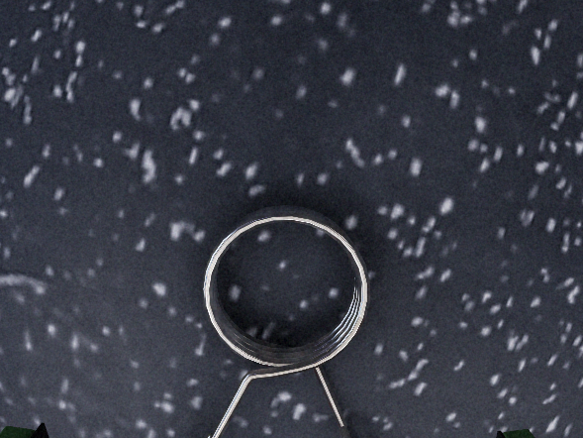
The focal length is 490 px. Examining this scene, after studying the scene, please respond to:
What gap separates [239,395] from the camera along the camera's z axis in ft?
0.553

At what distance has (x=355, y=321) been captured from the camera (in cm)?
16.7

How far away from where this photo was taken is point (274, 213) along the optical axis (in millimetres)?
161

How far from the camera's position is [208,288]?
0.165m

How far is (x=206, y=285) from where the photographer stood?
0.540 ft

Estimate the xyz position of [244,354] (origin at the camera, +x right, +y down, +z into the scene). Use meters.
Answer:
(-0.016, 0.048, 0.170)

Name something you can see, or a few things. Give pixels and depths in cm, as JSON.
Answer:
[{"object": "silver spring clip", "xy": [351, 324], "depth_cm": 16.8}]

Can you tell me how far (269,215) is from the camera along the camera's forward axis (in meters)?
0.161

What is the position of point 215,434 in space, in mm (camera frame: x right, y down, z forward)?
(-28, 81, 171)

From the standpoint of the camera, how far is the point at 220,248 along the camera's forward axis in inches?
6.39

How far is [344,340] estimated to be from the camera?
6.60 inches
